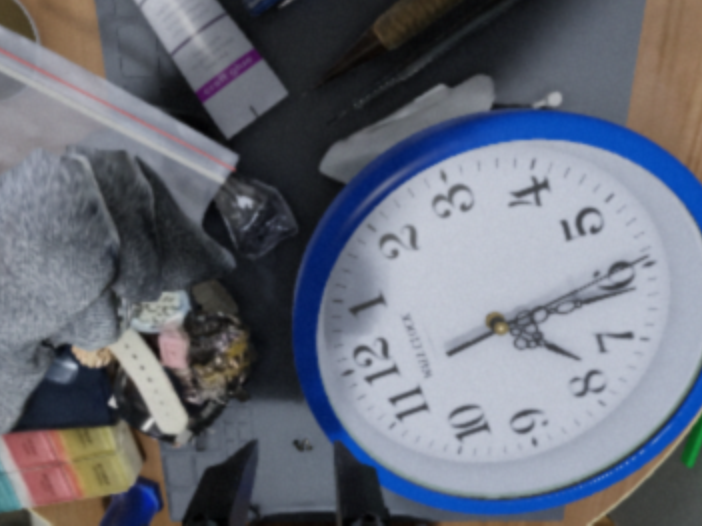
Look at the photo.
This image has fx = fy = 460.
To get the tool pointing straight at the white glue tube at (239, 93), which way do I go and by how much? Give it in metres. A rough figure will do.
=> left 0.04 / up 0.16
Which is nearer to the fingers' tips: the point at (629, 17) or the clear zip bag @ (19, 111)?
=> clear zip bag @ (19, 111)
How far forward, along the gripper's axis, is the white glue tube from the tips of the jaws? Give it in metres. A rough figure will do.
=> 0.08
